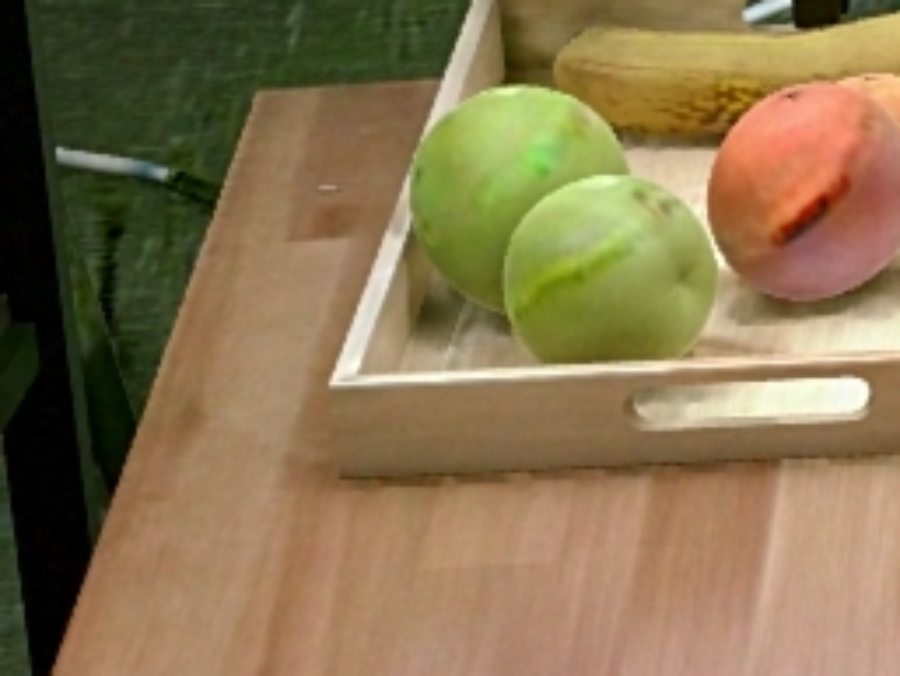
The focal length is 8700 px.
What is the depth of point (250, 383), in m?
3.11
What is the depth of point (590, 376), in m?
2.99
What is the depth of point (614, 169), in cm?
311.9
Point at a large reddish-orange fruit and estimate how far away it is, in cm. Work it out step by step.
Location: (803, 166)
Edge pixels: (812, 84), (812, 300)
Size in pixels = 300 - 84 = 216 px
Actual size ≈ 7.8 cm
Distance from the camera = focal length · actual size / size in pixels = 8700 · 7.8 / 216 = 314.2 cm
